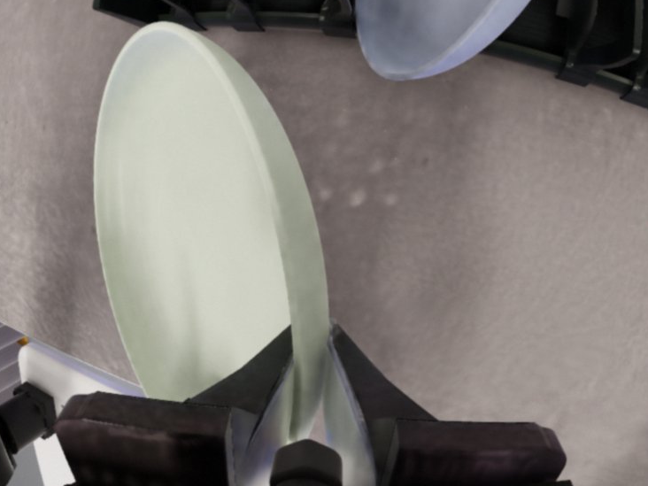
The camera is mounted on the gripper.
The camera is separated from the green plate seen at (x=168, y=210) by 204 millimeters.
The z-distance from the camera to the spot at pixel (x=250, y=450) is 69 millimeters.
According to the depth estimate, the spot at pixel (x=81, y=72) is 335 millimeters from the camera.
